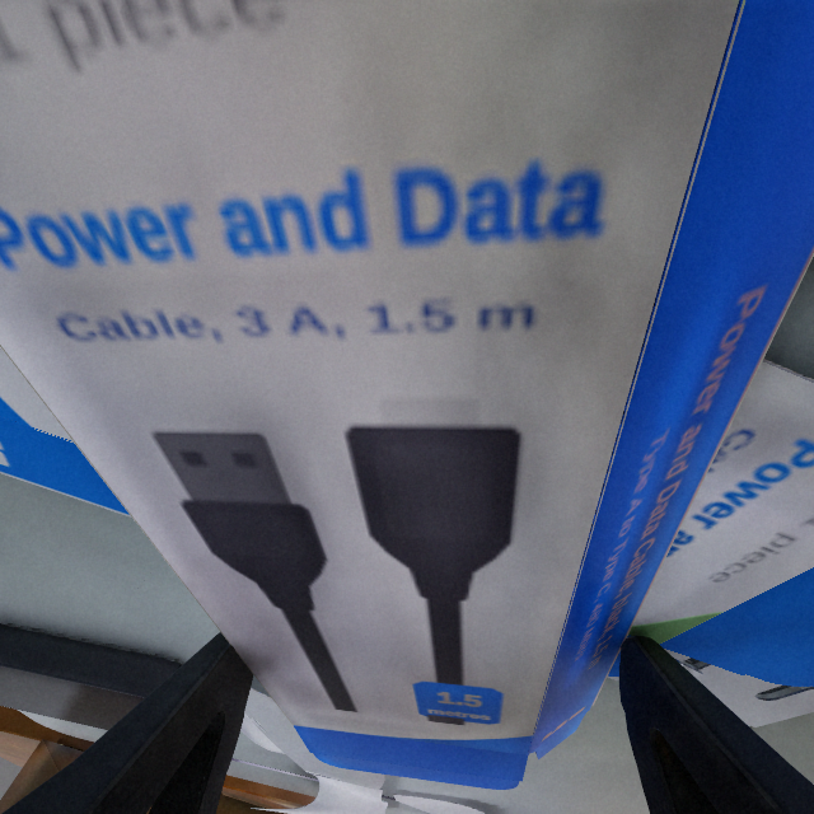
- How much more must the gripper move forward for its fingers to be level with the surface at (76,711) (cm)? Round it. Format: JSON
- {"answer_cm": 5}
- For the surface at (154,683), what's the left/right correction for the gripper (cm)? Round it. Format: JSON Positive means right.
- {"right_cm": -10}
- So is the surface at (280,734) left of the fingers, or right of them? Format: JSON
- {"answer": "left"}
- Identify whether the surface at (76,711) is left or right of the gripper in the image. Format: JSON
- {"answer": "left"}
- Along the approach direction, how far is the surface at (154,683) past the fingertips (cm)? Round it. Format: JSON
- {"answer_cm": 3}
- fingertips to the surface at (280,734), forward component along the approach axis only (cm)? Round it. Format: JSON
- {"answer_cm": 4}
